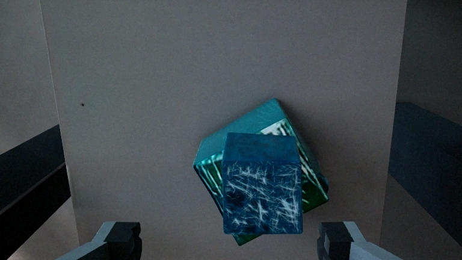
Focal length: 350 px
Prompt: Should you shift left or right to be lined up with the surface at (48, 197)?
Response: Hmm, left.

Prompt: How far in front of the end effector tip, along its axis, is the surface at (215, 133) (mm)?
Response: 210 millimeters forward.

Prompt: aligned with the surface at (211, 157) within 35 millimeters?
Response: Yes

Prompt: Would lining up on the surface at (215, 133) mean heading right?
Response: No

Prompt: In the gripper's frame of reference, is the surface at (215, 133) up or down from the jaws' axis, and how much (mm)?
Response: The up/down move of the end effector in its own frame that lines it up with the surface at (215, 133) is 20 millimeters down.

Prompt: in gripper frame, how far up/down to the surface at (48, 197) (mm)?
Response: Move 92 millimeters down.

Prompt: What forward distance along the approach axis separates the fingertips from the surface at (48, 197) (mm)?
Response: 208 millimeters from the fingertips.

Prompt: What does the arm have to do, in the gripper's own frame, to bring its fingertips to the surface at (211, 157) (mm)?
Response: The gripper should go 15 millimeters left, 16 millimeters down and 133 millimeters forward.

